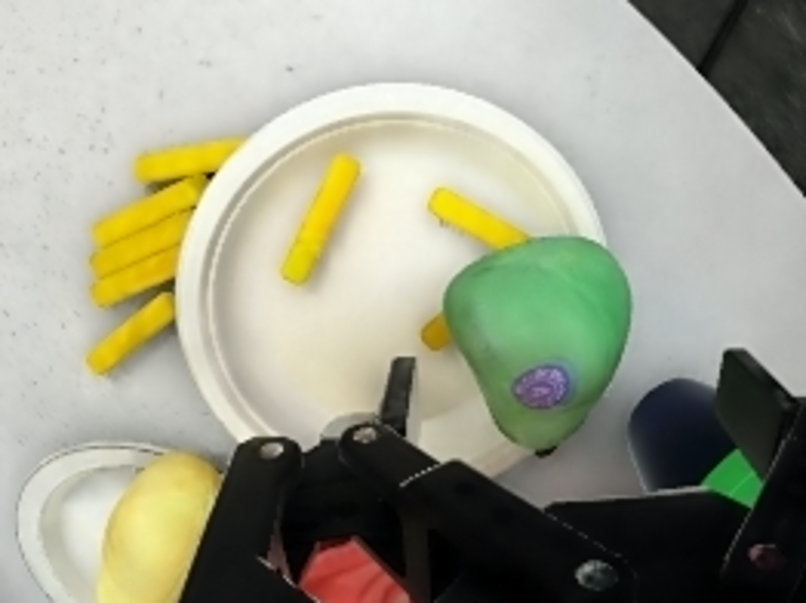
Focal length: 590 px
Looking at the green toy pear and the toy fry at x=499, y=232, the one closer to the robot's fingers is the green toy pear.
